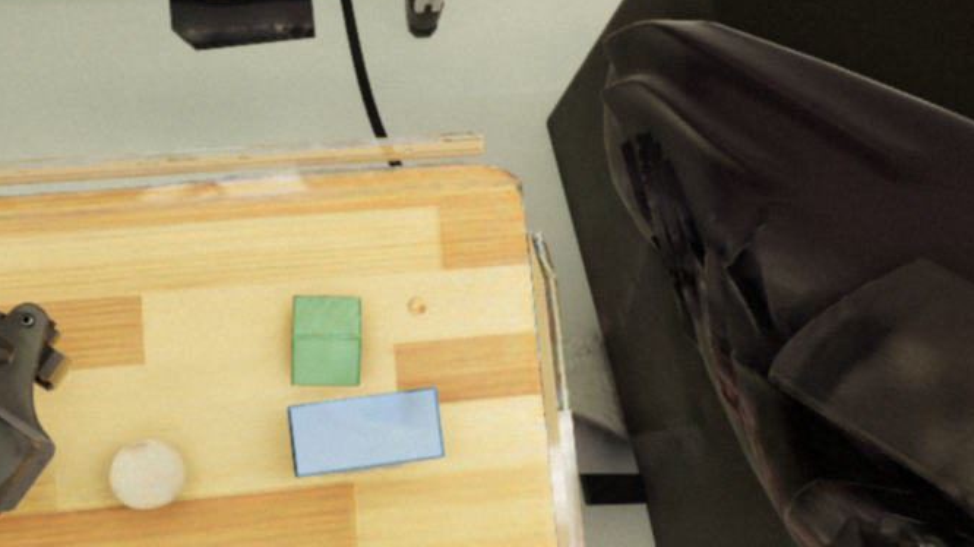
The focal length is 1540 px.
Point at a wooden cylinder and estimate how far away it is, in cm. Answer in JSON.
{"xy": [142, 464], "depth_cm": 63.2}
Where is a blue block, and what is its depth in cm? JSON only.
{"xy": [413, 427], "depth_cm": 62.4}
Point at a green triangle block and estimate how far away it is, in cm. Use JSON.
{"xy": [318, 316], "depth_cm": 67.2}
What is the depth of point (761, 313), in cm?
74.4
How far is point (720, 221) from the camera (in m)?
0.764
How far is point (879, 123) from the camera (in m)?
0.762
